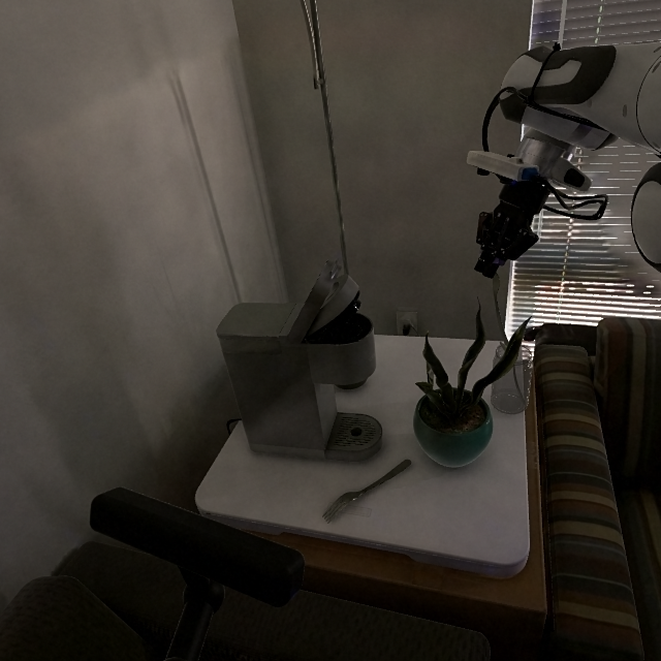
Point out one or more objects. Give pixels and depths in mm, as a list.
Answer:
- green plant (444, 429): 907 mm
- gray coffee maker (282, 400): 938 mm
- silver fork (391, 473): 951 mm
- floor lamp (316, 22): 1059 mm

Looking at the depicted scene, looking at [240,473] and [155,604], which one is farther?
[240,473]

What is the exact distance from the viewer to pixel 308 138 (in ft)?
4.959

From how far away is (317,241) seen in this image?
5.554 ft

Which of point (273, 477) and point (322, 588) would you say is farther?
point (273, 477)

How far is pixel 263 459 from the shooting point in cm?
102.5

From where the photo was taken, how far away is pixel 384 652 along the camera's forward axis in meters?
0.740

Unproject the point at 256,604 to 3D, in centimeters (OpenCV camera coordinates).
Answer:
(-11.9, 44.2, 82.1)

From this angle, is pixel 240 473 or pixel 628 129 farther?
pixel 240 473

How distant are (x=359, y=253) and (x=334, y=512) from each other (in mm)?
978

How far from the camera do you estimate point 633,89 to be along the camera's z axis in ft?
1.649

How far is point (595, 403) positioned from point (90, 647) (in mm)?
1050

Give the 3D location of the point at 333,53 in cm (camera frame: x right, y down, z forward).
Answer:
(0.7, -74.3, 136.4)

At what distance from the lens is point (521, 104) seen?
69.3cm

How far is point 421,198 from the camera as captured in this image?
4.969ft

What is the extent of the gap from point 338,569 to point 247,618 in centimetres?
16.1

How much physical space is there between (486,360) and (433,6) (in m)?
0.872

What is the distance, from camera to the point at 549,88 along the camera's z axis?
60.8cm
